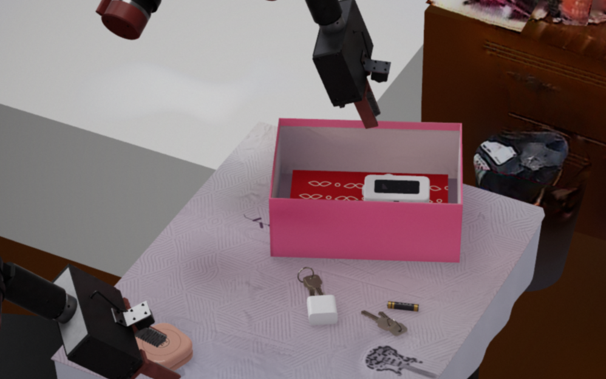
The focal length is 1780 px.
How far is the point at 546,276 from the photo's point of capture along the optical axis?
3.374 metres

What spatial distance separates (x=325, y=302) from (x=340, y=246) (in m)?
0.120

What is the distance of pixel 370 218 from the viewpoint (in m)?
2.534

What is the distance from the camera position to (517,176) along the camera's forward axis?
3277 mm

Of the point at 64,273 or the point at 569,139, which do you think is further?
the point at 569,139

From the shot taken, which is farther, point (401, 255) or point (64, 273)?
point (401, 255)

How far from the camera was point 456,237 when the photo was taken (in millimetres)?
2546

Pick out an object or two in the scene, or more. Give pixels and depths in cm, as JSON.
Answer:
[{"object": "open pink box", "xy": [347, 147], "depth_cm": 269.8}, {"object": "white charger plug", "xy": [322, 310], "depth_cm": 246.7}]

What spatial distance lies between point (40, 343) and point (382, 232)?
630 millimetres

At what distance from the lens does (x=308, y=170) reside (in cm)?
273.0

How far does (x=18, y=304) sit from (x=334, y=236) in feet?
1.855

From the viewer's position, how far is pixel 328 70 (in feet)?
8.158

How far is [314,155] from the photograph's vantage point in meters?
2.711

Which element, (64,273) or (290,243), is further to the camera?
(290,243)

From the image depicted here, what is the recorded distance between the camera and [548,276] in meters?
3.377

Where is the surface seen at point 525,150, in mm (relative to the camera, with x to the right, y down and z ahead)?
(415, -72, 3331)

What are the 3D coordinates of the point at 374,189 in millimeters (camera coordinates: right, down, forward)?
(104, 0, 2613)

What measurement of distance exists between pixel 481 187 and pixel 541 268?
0.202m
